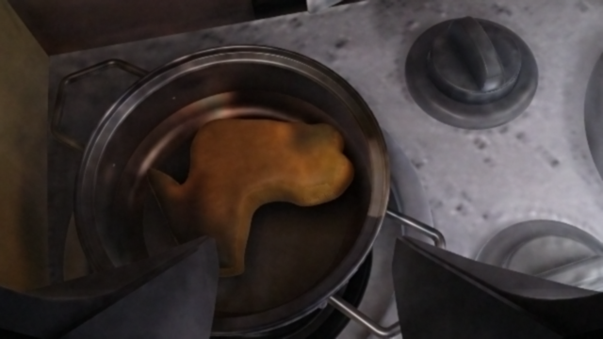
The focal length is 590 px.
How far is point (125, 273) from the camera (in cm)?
8.4
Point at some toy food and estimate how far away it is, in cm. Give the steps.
Pixel: (221, 194)
Edge pixels: (174, 237), (318, 123)
Size in the image = sqrt((318 - 174)**2 + (237 - 123)**2) = 184 px
Physical size ~ 5.9 cm
Distance = focal length * physical size / size in the image = 590 * 5.9 / 184 = 18.9 cm
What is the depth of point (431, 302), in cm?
10.1
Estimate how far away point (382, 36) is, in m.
0.259
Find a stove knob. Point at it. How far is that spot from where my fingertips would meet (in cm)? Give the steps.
Where the fingertips would meet: at (305, 251), depth ~ 13.6 cm
Stove knob: at (469, 53), depth ~ 23.1 cm
Forward = object depth - fingertip depth = 23.1 - 13.6 = 9.5 cm
Right of the fingertips ~ 6.5 cm
Down from the fingertips ~ -6.4 cm
Distance = sqrt(forward**2 + right**2 + down**2) = sqrt(9.5**2 + 6.5**2 + (-6.4)**2) = 13.2 cm
